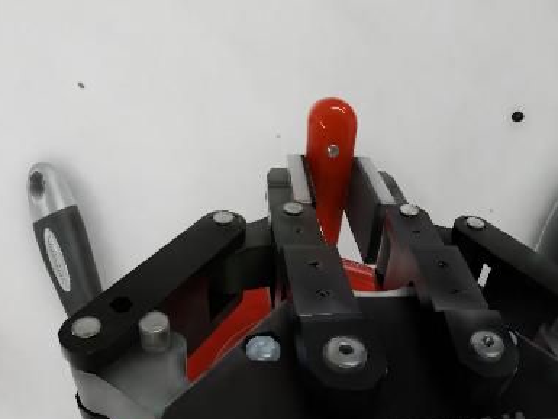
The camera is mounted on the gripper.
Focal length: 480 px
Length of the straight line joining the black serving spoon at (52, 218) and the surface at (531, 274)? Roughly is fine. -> 23 cm
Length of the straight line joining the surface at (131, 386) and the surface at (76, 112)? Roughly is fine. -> 23 cm
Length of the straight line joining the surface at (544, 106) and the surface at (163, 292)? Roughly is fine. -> 30 cm
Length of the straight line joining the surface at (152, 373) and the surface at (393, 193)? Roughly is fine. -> 10 cm
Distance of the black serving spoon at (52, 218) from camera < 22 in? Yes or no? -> yes
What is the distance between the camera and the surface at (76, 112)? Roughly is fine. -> 27 cm
